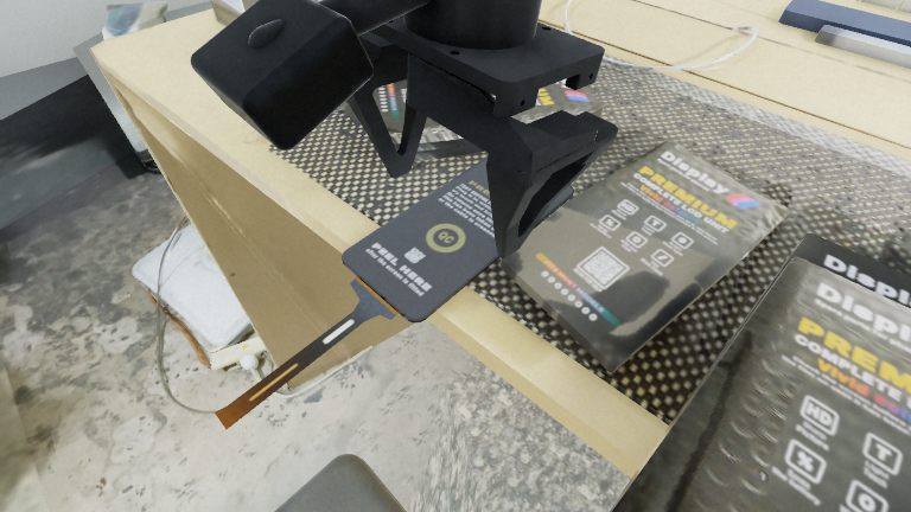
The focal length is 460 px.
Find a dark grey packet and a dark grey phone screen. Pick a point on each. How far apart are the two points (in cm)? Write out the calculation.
Dark grey packet: pixel (660, 215), depth ≈ 30.1 cm
Dark grey phone screen: pixel (369, 305), depth ≈ 26.3 cm
Difference in the image plane ≈ 19.2 cm
Depth difference = 30.1 - 26.3 = 3.8 cm
Total distance = √(difference in the image plane² + depth difference²) = √(19.2² + 3.8²) = 19.6 cm
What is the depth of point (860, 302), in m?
0.206
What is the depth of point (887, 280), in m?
0.225
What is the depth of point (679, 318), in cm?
26.1
